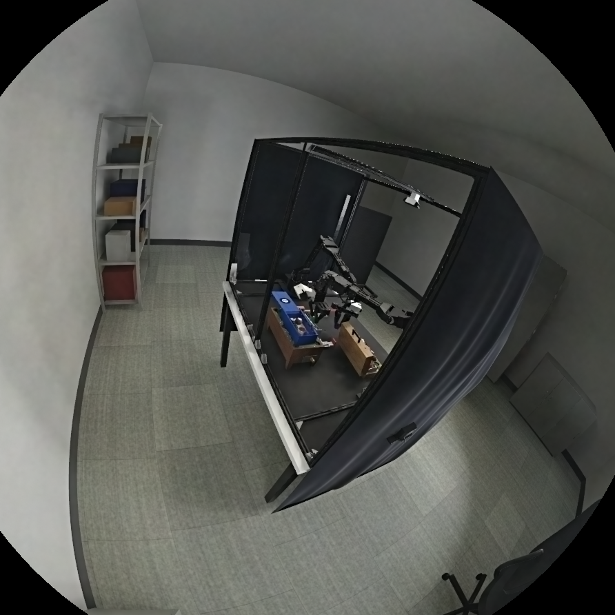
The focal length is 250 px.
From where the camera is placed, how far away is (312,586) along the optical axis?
70.7 cm

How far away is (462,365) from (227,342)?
1509 mm

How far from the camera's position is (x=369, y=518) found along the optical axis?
3.716 ft

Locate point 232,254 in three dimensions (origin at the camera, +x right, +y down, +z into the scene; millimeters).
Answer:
(-452, -328, 1449)

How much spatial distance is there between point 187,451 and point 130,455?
0.364 meters

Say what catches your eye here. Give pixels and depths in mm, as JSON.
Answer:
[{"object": "case", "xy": [354, 342], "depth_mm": 1117}, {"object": "pool table", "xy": [283, 338], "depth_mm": 1063}]

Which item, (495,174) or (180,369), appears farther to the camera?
(180,369)

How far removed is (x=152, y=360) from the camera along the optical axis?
1.662m

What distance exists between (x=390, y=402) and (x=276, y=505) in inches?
45.25

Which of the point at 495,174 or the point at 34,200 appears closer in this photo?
the point at 495,174

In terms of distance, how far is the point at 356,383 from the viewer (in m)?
1.109

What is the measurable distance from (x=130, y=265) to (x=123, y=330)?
623mm

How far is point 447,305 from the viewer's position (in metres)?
0.376

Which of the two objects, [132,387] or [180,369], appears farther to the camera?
[180,369]

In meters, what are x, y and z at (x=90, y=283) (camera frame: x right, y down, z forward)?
(-1.780, -0.218, 1.503)

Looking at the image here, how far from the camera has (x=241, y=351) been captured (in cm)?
209.0

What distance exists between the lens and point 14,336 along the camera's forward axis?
48.3 centimetres

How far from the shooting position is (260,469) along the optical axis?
1275 millimetres
